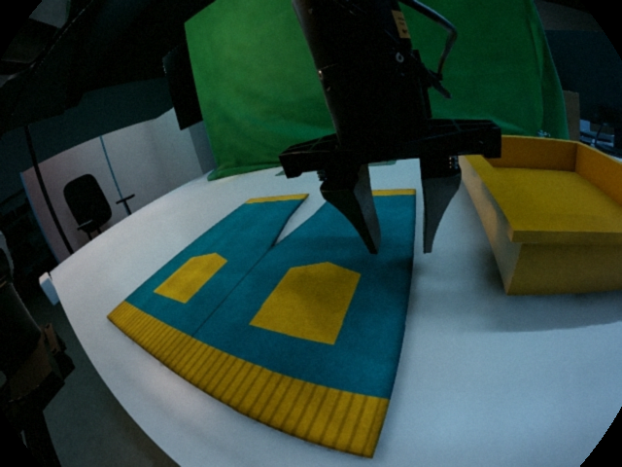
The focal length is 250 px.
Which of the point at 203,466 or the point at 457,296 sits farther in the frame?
the point at 457,296

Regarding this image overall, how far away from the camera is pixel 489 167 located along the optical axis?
7.32 inches

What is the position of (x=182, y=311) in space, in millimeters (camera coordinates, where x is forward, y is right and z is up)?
(192, -115, -70)

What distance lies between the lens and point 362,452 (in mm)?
76

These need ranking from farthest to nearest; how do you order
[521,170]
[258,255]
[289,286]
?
[521,170]
[258,255]
[289,286]

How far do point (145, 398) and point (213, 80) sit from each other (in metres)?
0.83

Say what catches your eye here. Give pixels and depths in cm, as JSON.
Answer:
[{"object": "shorts", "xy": [276, 321], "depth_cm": 16.4}]

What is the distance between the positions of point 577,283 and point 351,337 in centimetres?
17.6

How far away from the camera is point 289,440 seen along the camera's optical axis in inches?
3.59

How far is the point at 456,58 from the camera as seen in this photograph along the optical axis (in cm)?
38.4

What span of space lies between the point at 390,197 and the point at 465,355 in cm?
23.8

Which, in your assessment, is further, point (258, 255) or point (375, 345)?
point (258, 255)

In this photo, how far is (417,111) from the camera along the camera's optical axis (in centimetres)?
10.8

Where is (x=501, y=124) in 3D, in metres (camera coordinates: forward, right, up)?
(0.407, 0.443, 0.253)

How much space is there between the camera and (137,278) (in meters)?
0.28

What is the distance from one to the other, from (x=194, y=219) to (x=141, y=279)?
0.19 meters

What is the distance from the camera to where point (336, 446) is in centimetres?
8.1

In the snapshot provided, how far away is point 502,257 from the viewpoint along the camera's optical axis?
14.7 centimetres
